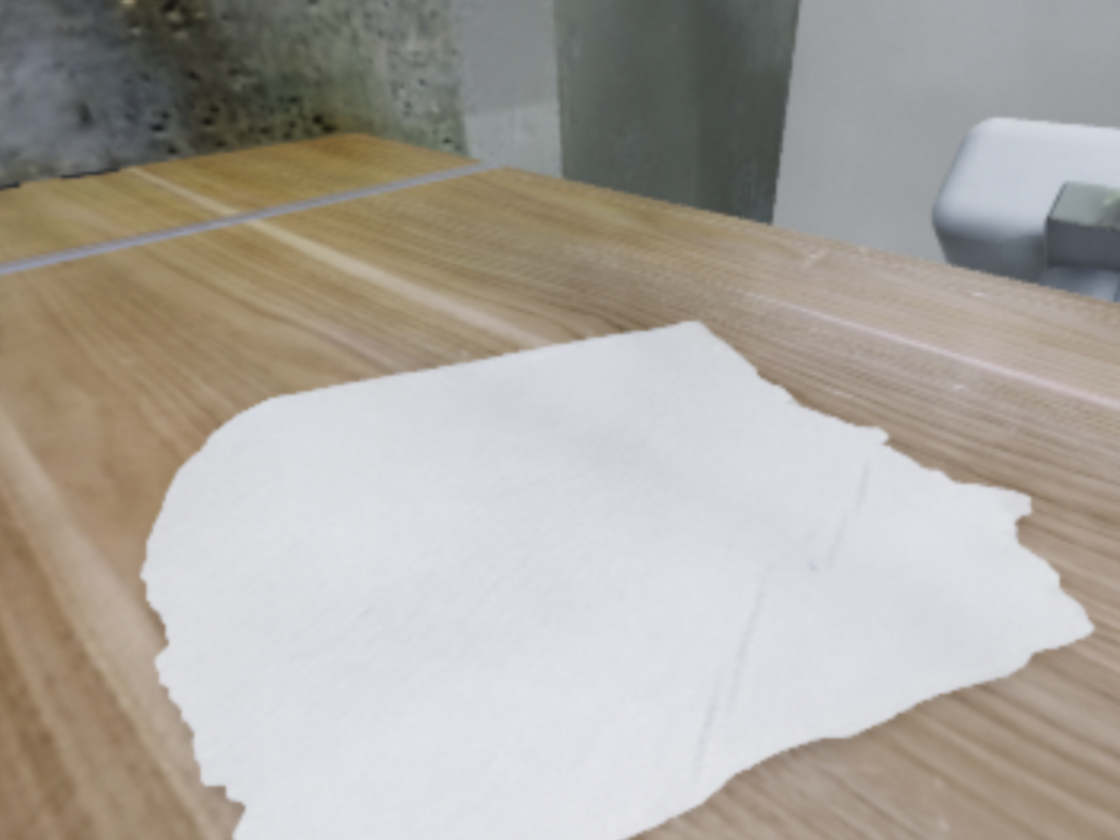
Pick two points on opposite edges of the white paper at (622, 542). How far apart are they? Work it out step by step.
Physical size ~ 20.7 cm
Edges: (194, 735), (877, 429)
Size in pixels = sqrt((877 - 194)**2 + (735 - 429)**2) = 748 px
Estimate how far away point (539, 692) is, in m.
0.15
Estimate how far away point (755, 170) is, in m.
1.24
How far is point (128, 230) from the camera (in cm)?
43.2
